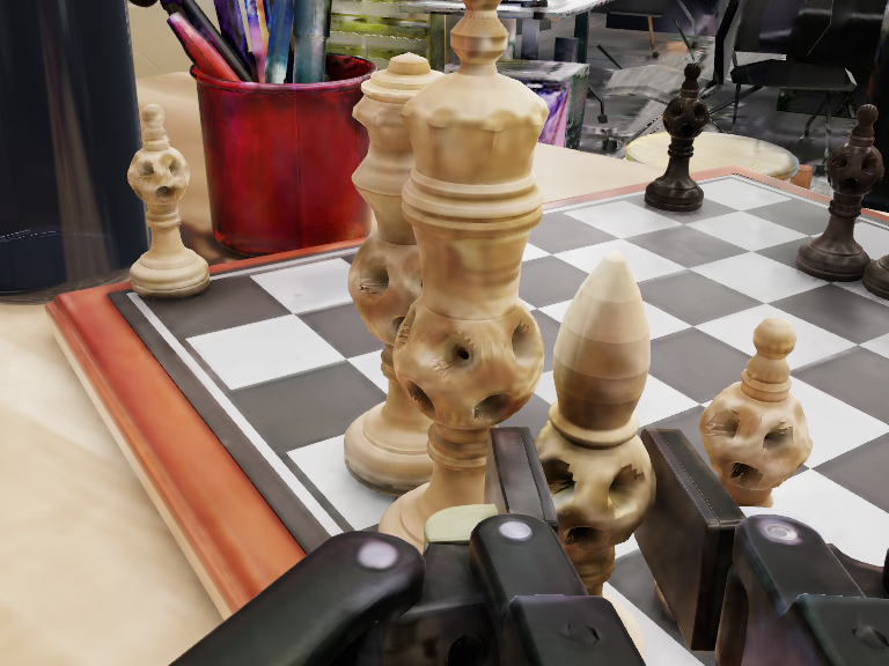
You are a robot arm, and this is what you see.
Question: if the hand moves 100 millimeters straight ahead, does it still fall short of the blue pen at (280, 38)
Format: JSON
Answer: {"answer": true}

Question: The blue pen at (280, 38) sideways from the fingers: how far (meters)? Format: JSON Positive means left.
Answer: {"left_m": 0.085}

